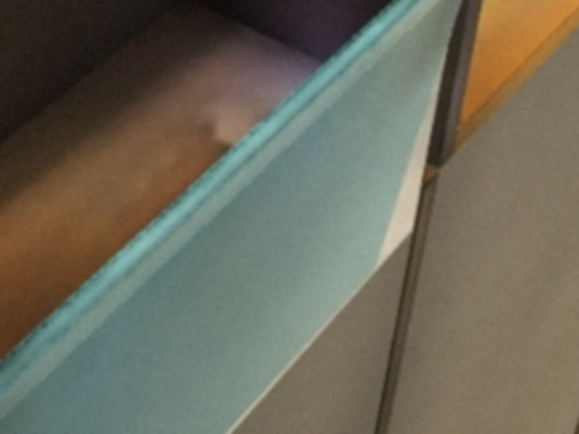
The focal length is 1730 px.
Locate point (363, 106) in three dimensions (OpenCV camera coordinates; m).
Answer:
(0.016, -0.024, 0.381)

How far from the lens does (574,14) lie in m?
0.648

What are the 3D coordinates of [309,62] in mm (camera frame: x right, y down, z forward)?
(5, -39, 438)

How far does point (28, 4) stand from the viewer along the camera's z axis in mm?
395

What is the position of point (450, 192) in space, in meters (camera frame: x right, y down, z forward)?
(0.058, -0.009, 0.616)

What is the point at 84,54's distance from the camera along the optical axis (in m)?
0.422

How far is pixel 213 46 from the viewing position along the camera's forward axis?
0.439m

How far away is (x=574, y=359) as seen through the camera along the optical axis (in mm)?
987

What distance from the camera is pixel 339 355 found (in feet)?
1.918

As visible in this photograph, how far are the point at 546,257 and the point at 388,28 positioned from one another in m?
0.457

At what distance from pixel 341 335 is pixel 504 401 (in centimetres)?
30.6

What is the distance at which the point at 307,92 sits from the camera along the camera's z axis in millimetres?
330

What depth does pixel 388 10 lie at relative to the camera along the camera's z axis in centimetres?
35.2

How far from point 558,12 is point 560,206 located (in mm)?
155

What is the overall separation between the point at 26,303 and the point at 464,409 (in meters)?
0.451

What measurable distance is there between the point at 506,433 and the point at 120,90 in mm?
528

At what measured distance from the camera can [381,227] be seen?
1.470 feet

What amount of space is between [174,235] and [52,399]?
1.43 inches
